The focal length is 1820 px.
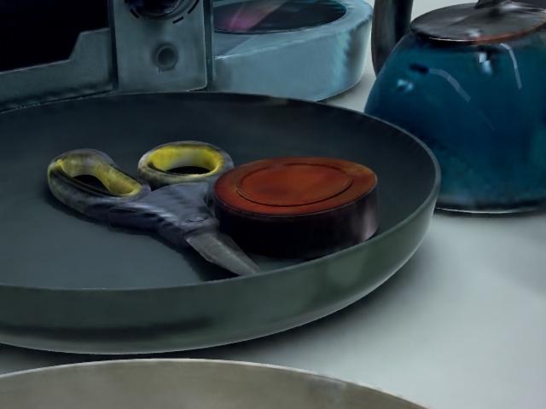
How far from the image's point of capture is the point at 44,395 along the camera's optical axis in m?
0.60

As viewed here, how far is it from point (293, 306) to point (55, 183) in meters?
0.20

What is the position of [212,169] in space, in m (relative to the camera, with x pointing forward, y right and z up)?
(0.862, -0.029, 0.017)

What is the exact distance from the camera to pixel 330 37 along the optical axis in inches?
38.21

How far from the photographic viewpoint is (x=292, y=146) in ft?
2.85

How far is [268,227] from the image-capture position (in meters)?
0.76

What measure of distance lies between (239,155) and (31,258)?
0.14 meters

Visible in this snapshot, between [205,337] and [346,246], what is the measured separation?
0.11m

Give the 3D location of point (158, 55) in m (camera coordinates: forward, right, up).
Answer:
(0.909, -0.057, 0.074)

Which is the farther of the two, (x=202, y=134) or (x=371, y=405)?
(x=202, y=134)

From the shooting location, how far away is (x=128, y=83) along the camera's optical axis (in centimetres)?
90.5

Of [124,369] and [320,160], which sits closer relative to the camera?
[124,369]

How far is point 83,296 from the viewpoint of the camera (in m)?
0.66

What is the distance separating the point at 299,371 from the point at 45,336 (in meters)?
0.13

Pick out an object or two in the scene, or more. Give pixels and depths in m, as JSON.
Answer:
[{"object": "scissors", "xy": [177, 206], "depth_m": 0.795}]

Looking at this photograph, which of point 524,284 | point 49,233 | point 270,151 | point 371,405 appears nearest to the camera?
point 371,405

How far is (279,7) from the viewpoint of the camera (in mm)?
1024

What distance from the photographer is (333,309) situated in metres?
0.70
